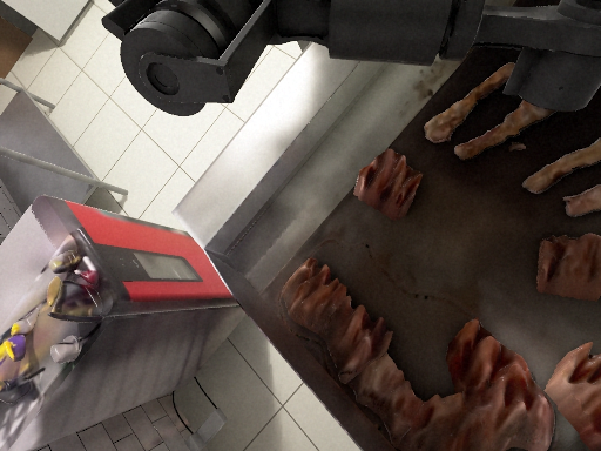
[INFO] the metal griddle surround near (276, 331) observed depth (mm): 439
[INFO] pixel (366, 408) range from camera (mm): 423
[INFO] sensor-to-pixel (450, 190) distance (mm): 440
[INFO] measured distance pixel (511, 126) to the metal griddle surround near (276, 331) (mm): 420
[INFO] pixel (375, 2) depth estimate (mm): 253
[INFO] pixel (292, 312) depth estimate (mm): 470
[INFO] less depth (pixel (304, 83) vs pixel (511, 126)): pixel (511, 126)
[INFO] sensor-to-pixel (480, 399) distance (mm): 372
